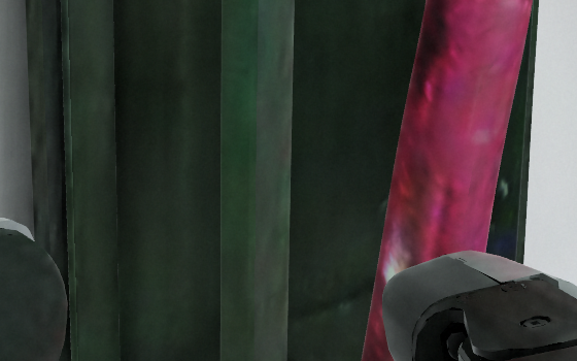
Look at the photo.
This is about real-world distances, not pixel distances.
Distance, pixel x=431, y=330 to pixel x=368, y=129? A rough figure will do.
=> 24 cm
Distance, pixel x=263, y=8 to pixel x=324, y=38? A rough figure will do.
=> 13 cm
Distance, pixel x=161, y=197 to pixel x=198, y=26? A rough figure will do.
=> 4 cm
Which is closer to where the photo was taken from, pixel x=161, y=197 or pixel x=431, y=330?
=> Pixel x=431, y=330
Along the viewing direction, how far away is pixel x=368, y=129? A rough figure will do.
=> 44 cm
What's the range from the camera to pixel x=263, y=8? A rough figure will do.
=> 28 cm
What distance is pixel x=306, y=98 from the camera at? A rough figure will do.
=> 41 cm
